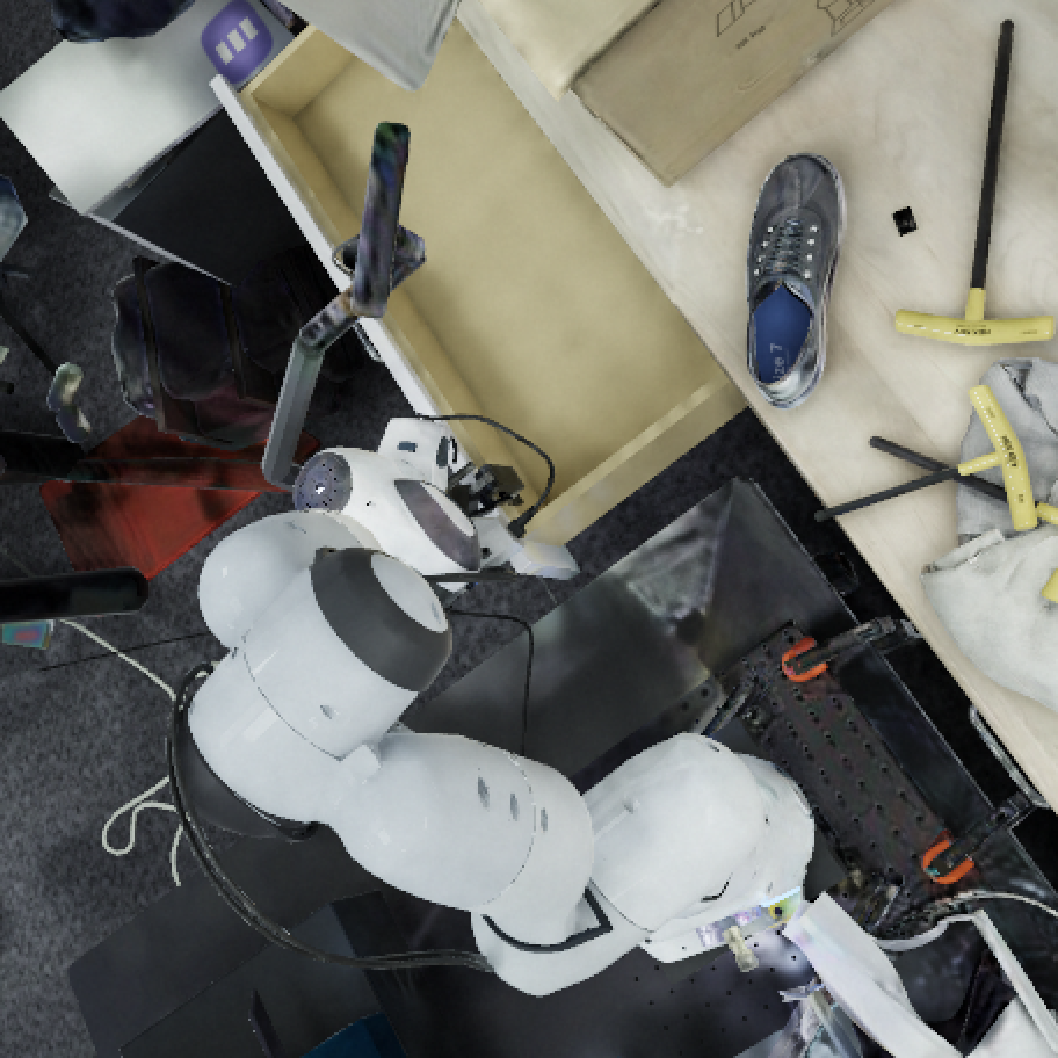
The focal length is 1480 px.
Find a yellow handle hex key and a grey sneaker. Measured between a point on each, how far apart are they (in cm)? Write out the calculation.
Yellow handle hex key: at (982, 400), depth ≈ 126.2 cm
Grey sneaker: at (796, 312), depth ≈ 138.1 cm
Difference across the image ≈ 14.5 cm
Depth difference = 138.1 - 126.2 = 11.9 cm
Distance = √(difference across the image² + depth difference²) = √(14.5² + 11.9²) = 18.8 cm
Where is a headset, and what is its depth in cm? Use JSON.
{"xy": [848, 954], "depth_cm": 128.5}
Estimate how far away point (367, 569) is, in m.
0.940
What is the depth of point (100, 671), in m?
2.884
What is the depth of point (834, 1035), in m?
1.318
